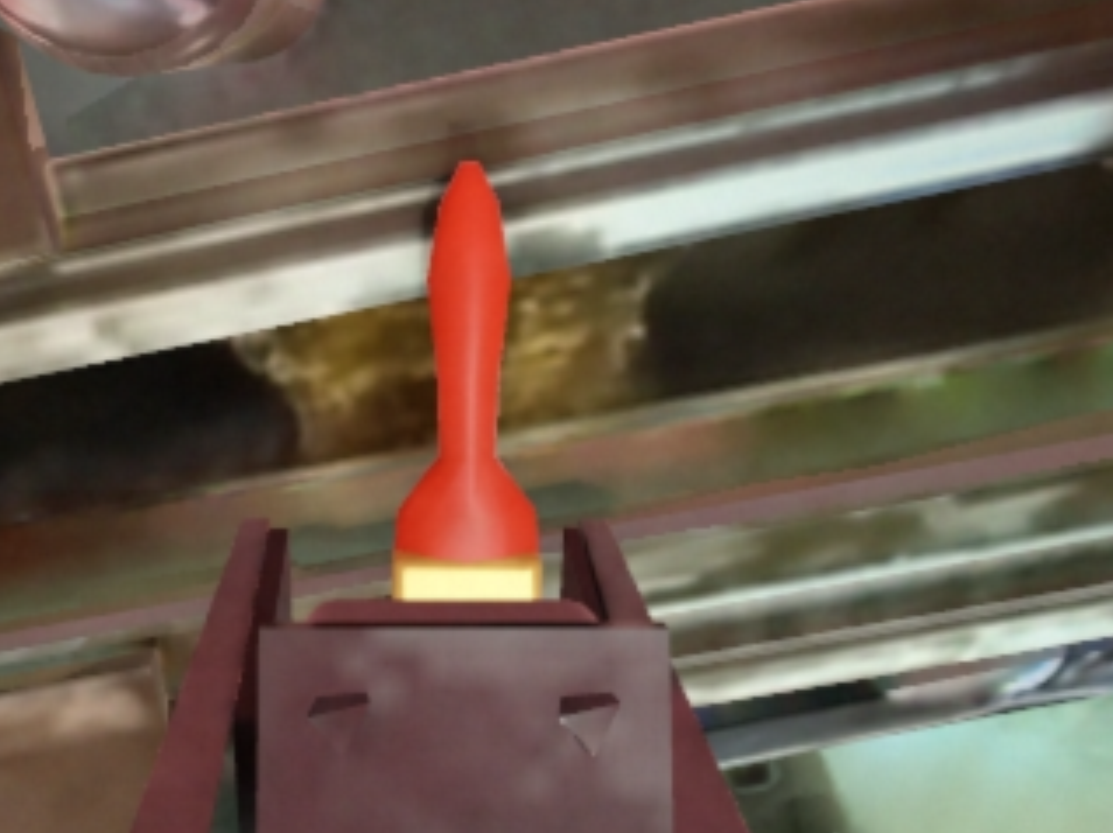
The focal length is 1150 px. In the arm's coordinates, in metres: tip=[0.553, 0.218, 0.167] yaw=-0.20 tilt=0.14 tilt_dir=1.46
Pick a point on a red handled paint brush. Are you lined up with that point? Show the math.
Red handled paint brush: at (481, 502)
Spot straight below the gripper: (414, 326)
Gap right in the picture ≈ 0.016 m
Gap up in the picture ≈ -0.028 m
Picture right, in the arm's axes = (cos(yaw), sin(yaw)) = (cos(-0.20), sin(-0.20)) = (0.980, -0.199)
Picture up, in the arm's axes = (-sin(yaw), cos(yaw)) = (0.199, 0.980)
Move = gap right × picture right + gap up × picture up = 0.016 × (0.980, -0.199) + (-0.028) × (0.199, 0.980) = (0.010, -0.031) m
New position = tip + move = (0.553, 0.218) + (0.010, -0.031) = (0.563, 0.187) m
Length of the move = √(0.010² + (-0.031)²) = 0.033 m
Lined up (within 0.02 m)? 0.033 ≥ 0.02, so no
